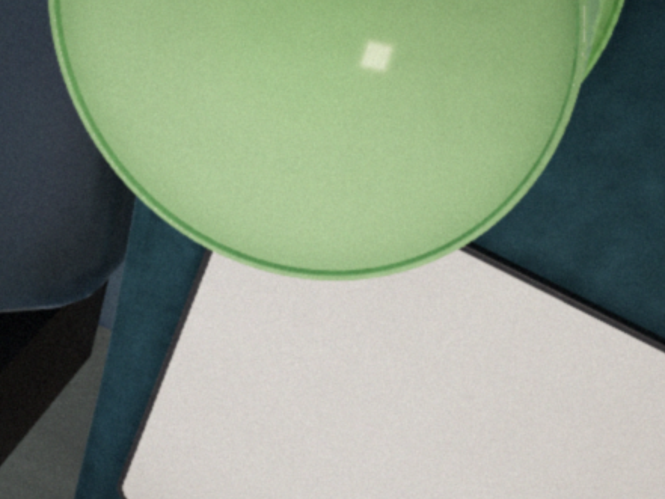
Does the spot at (255, 404) lie farther from the camera than the spot at (329, 131)?
=> Yes
depth from camera for the spot at (539, 358)
In cm, please. Round it. Number only.
=> 35
Say whether the spot at (239, 146) sits closer to the lens than the spot at (433, 457) does.
=> Yes
What's the z-distance of the spot at (261, 389) from the camera, in cm? Round it. Number only.
=> 39
